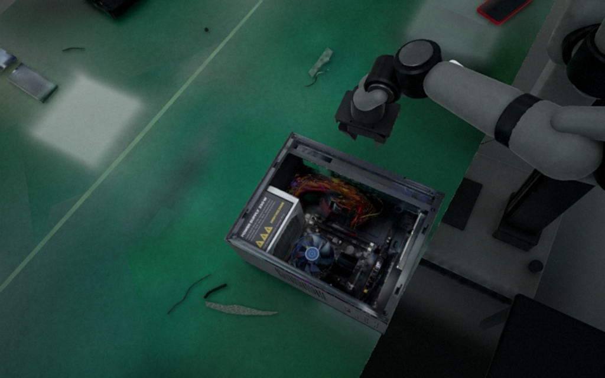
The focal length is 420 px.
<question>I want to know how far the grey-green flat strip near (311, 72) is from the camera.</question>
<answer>Approximately 47.0 inches.</answer>
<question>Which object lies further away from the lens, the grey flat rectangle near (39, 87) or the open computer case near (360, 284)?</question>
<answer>The grey flat rectangle.</answer>
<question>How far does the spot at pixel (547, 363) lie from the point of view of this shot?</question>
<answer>Approximately 42.9 inches.</answer>
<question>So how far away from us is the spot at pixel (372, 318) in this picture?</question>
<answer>Approximately 29.8 inches.</answer>
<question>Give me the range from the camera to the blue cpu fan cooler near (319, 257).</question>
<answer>Approximately 35.2 inches.</answer>
